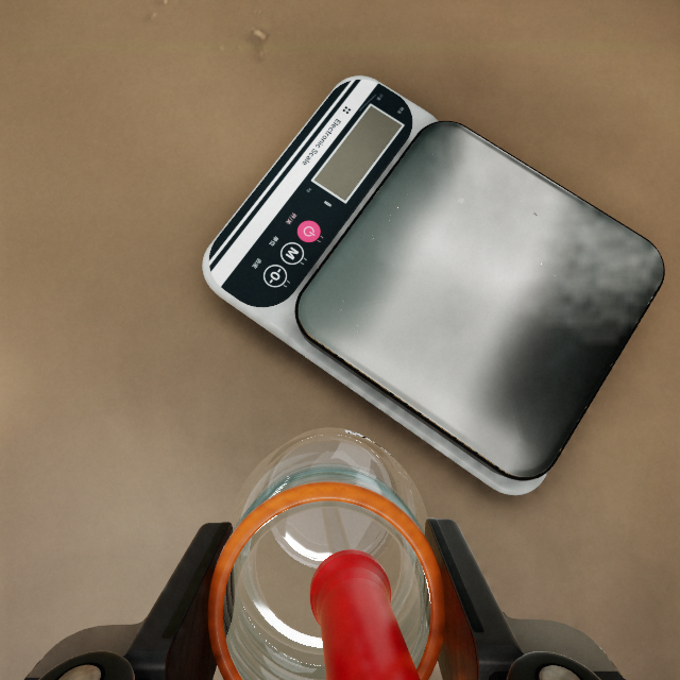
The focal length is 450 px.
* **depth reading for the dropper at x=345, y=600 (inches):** 3
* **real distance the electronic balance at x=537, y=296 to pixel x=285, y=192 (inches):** 5
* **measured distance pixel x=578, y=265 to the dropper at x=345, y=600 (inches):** 8
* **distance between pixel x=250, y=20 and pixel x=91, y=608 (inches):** 13
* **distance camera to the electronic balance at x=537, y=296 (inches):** 8
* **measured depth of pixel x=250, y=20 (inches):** 11
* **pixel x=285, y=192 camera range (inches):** 9
